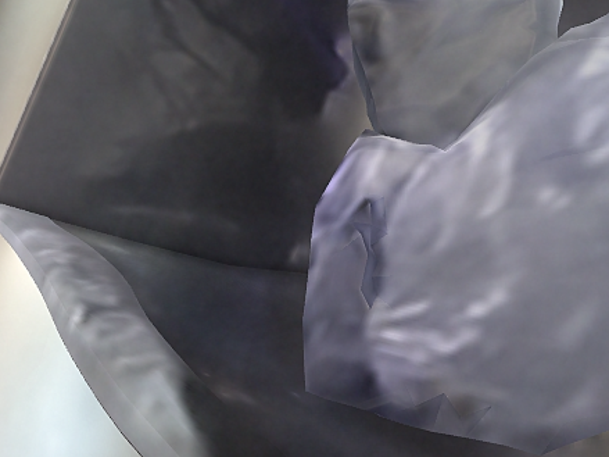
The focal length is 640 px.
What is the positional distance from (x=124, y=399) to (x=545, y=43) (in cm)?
22.4

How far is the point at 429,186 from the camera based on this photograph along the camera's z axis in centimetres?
27.3

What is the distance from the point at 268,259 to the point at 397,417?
0.29 m

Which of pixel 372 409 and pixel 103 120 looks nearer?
pixel 372 409

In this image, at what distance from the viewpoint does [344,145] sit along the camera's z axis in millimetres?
534

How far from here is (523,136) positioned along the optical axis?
0.836ft

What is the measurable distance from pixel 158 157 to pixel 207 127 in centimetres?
4.5

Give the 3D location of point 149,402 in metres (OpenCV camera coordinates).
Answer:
(-0.054, 0.060, 0.221)

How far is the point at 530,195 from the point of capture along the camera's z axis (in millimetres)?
247

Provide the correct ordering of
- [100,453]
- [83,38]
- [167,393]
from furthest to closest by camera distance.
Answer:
[100,453] → [83,38] → [167,393]

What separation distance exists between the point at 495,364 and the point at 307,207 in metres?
0.32

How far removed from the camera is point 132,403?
0.723ft

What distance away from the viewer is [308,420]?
0.886 feet

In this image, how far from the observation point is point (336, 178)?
30.5 centimetres

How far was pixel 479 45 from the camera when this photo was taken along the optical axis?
0.29 m

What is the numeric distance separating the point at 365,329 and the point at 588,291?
8.7 cm

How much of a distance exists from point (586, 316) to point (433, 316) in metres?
0.06

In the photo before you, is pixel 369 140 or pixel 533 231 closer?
pixel 533 231

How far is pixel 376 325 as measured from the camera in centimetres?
26.5

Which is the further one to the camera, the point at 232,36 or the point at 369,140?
the point at 232,36

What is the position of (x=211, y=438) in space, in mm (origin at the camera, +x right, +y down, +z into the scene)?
(-31, 69, 211)

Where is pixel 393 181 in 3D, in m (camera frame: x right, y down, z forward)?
(0.038, -0.021, 0.283)

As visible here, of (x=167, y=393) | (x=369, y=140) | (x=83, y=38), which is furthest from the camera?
(x=83, y=38)
